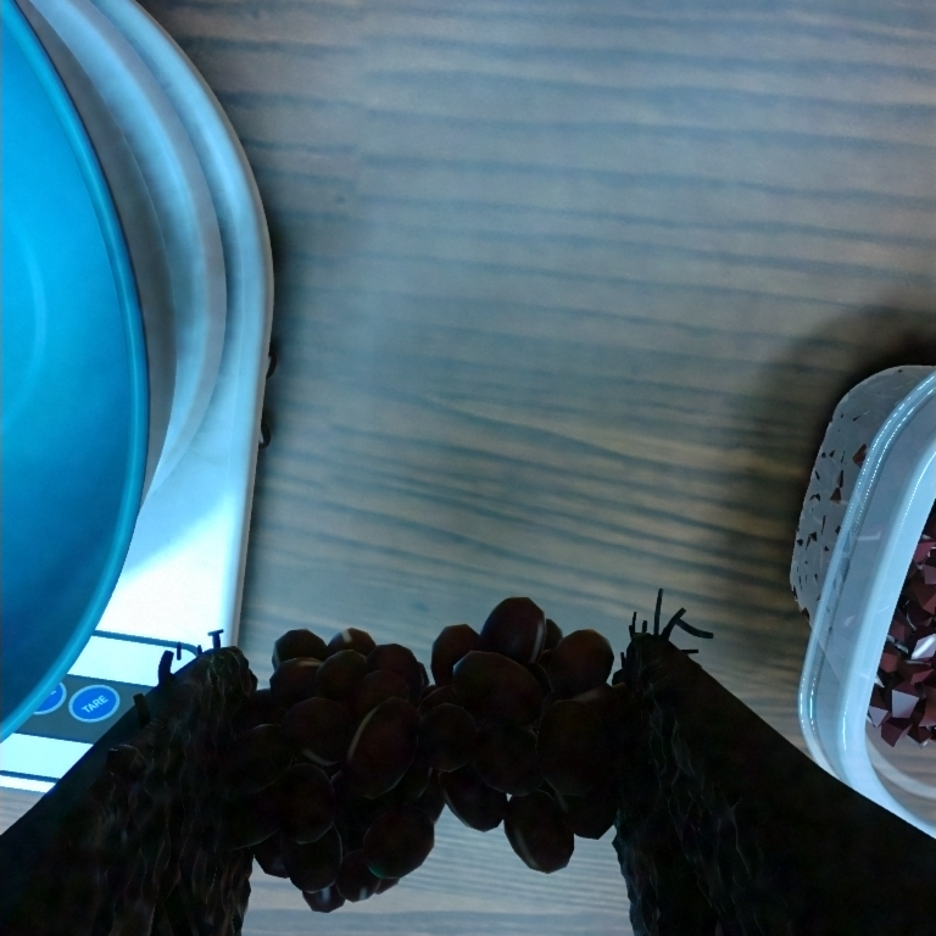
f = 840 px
**Question:** In the gripper's frame, what is the left/right and up/down move toward the surface at (687, 188)? Round it. Write numbers in words.
**Answer:** Right: six centimetres, up: three centimetres

**Question:** Check which is nearer my gripper tips — the surface at (609, 592) or the surface at (73, 306).
**Answer:** The surface at (73, 306)

**Question:** Ignoring left-right and up-down, how far ahead of the fingers along the tool axis is the surface at (687, 188)? Round it. Write numbers in words.
**Answer:** Fourteen centimetres

